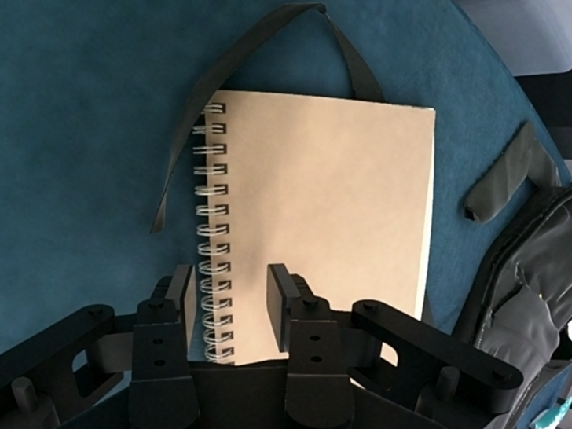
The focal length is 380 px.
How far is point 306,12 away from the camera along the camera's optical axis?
0.590 feet

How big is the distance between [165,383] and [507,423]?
1.923 feet

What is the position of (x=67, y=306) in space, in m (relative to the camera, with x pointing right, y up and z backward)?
(-0.093, -0.041, -0.139)

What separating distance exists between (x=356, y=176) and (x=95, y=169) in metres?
0.128

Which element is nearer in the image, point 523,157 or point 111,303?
point 111,303

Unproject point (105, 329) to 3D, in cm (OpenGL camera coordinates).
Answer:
(-5.1, -3.4, -9.6)

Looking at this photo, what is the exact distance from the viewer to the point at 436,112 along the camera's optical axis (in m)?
0.246

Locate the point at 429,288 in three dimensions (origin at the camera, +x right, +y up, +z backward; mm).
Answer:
(110, -57, -270)

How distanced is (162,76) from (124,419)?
134 millimetres

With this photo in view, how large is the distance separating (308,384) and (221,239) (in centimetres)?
10.5

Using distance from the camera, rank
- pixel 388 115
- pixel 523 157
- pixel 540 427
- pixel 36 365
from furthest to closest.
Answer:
pixel 540 427, pixel 523 157, pixel 388 115, pixel 36 365

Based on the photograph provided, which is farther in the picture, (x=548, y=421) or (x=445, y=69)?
(x=548, y=421)

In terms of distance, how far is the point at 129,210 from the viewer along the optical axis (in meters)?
0.149

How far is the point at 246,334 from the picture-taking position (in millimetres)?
175

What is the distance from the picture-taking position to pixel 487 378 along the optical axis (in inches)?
2.89

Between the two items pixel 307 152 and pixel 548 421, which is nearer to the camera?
pixel 307 152

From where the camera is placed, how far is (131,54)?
13.8 centimetres

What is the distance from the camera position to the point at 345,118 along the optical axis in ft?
0.605

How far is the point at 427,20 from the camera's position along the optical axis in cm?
23.3

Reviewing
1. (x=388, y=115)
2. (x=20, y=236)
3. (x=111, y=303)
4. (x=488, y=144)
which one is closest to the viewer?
(x=20, y=236)

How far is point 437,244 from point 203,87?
20.5 cm

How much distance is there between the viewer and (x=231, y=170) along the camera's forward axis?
16.0 cm

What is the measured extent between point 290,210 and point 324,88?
2.71 inches
